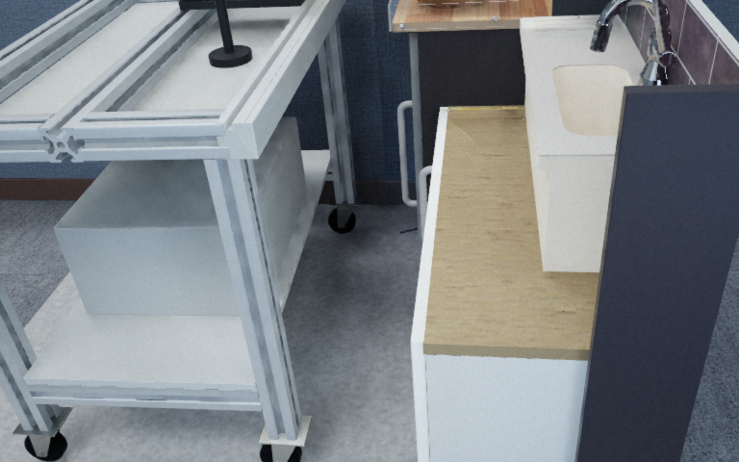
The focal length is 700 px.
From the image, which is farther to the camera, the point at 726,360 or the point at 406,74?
the point at 406,74

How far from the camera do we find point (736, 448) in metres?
0.99

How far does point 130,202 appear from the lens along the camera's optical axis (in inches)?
39.45

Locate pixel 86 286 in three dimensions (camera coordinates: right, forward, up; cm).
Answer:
(-41.3, 101.4, -8.1)

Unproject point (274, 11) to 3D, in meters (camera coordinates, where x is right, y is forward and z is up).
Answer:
(-0.158, 1.161, 0.367)

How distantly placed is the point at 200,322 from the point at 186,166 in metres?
0.25

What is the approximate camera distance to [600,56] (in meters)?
0.75

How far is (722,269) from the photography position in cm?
48.3

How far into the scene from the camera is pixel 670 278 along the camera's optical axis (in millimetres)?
494

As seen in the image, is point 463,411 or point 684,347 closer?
point 684,347

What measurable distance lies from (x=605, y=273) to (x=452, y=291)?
6.44 inches

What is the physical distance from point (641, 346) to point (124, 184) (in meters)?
0.79

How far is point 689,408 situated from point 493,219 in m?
0.26

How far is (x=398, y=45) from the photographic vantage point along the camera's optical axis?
1407 mm

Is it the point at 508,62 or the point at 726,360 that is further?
the point at 726,360

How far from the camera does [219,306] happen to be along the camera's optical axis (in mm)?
1007

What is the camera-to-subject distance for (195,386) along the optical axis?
0.92 metres
